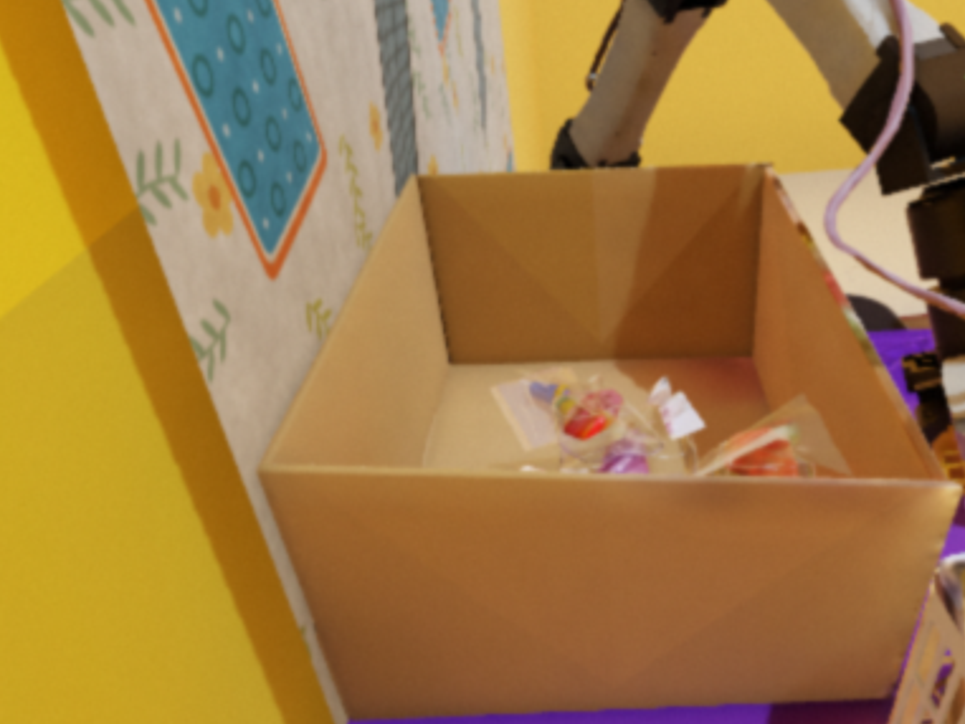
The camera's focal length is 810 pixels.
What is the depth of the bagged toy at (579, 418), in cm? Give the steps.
Actual span ≈ 5.0 cm
Edge pixels: (557, 439), (612, 389)
Apparent span = √((612 - 557)² + (439 - 389)²) = 74 px
Depth = focal length · actual span / apparent span = 810 · 5.0 / 74 = 54.7 cm
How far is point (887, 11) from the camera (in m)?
0.497
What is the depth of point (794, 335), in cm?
59.4
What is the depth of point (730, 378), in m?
0.730
